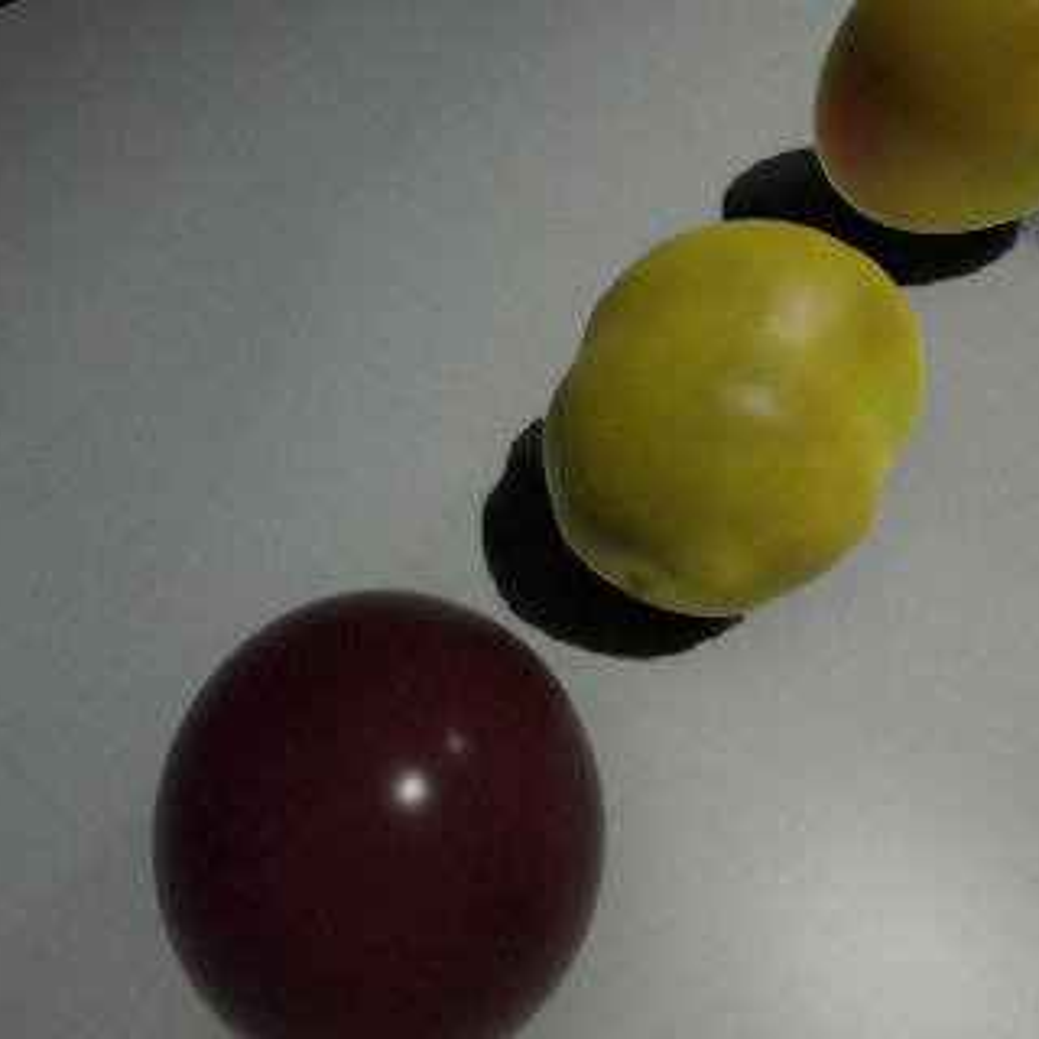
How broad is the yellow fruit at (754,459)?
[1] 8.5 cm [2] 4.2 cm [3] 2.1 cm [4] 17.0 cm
2

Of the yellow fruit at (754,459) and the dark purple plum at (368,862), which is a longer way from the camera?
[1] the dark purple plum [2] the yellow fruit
2

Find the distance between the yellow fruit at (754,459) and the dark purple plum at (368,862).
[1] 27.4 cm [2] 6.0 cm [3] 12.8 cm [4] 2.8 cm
2

